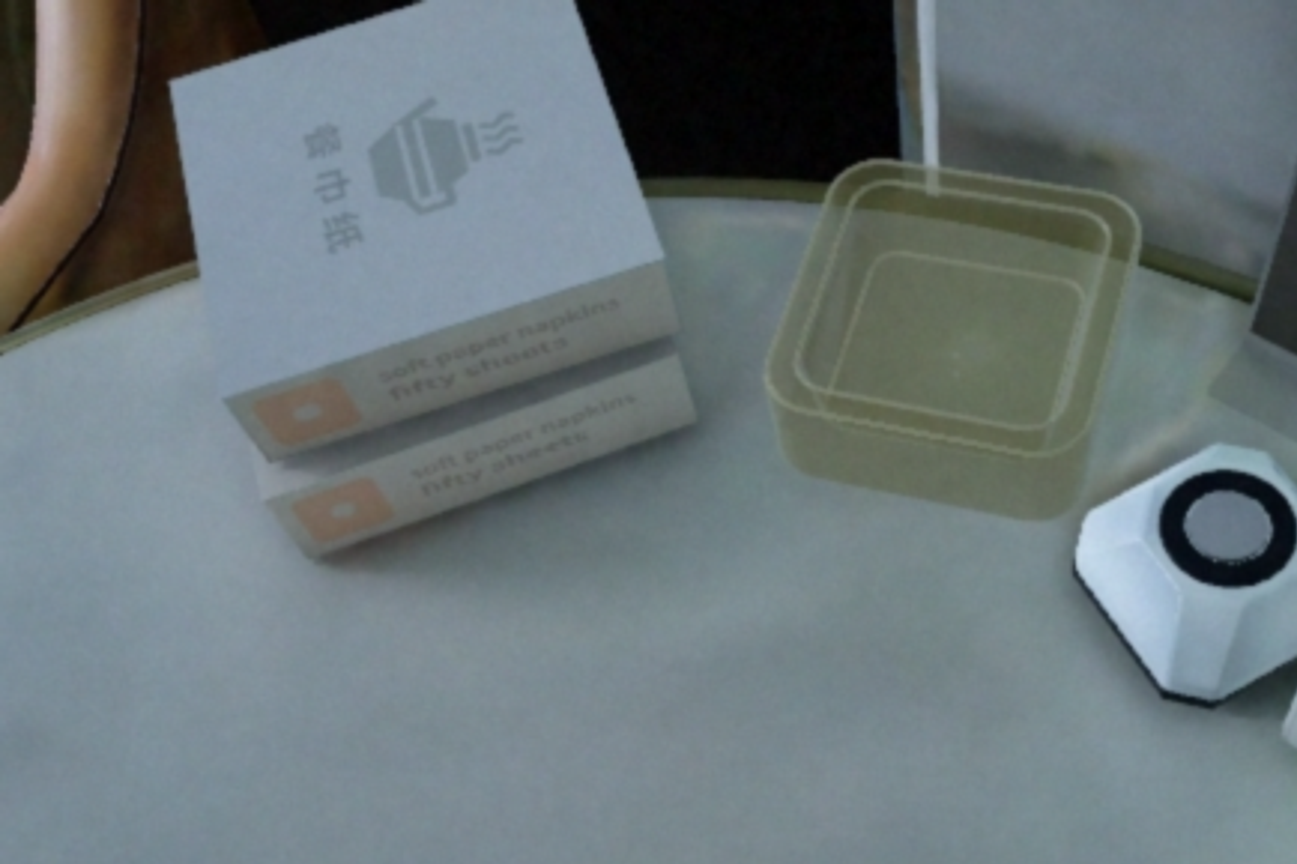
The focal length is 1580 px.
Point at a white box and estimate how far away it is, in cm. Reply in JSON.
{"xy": [509, 168], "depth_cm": 42.4}
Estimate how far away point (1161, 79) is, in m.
0.43
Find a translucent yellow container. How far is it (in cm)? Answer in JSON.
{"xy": [924, 366], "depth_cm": 44.6}
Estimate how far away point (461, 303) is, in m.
0.41
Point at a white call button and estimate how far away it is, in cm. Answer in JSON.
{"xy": [1187, 608], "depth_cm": 38.2}
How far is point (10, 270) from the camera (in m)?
0.56
